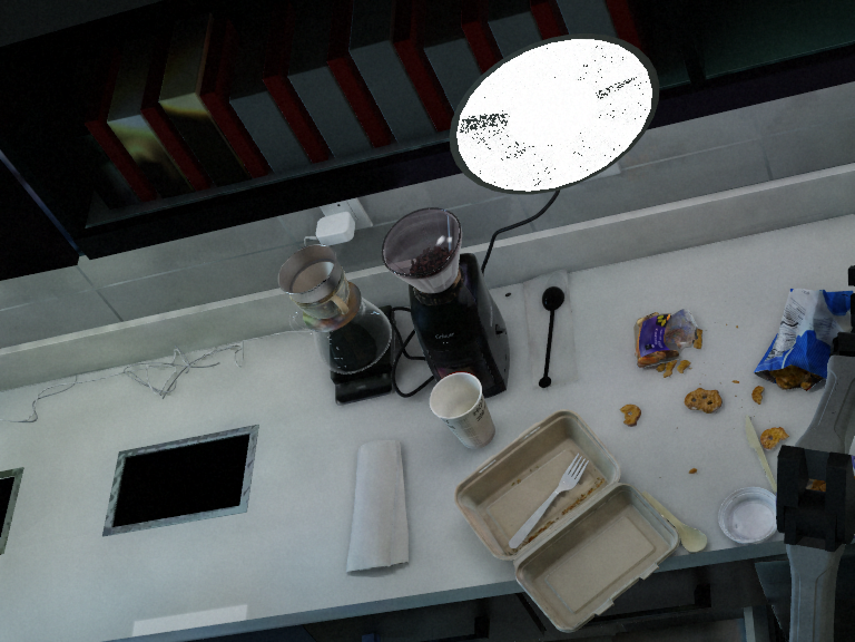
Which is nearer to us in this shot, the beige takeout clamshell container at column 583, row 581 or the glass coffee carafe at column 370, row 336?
the beige takeout clamshell container
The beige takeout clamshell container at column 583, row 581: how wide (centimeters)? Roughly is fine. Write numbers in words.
twenty-two centimetres
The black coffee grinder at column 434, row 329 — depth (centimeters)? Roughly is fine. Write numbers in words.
two hundred forty-eight centimetres
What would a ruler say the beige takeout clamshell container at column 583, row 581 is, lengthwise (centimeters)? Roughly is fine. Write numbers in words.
thirty centimetres
